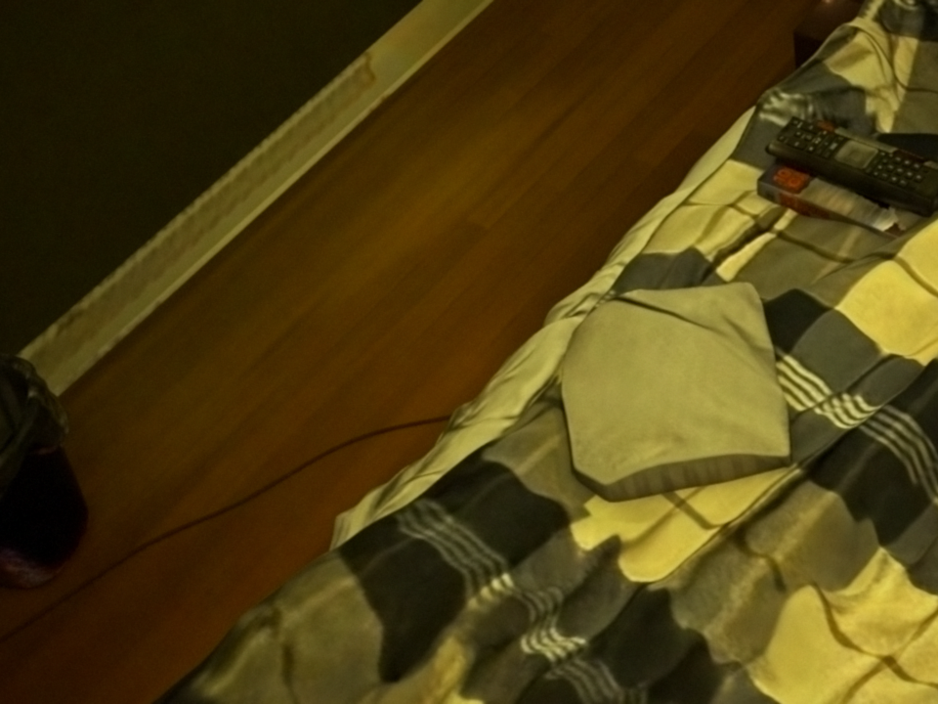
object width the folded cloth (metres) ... 0.19
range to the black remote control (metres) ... 1.37
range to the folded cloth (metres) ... 1.20
